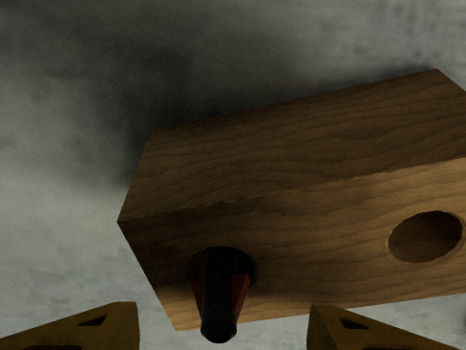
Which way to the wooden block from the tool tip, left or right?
Right
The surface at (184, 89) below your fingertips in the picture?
No
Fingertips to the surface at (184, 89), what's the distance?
7.6 centimetres
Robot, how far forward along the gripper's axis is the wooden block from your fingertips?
1.4 centimetres
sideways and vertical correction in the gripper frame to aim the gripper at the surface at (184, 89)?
Left by 1.4 centimetres and up by 4.0 centimetres
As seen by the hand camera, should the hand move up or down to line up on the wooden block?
Up
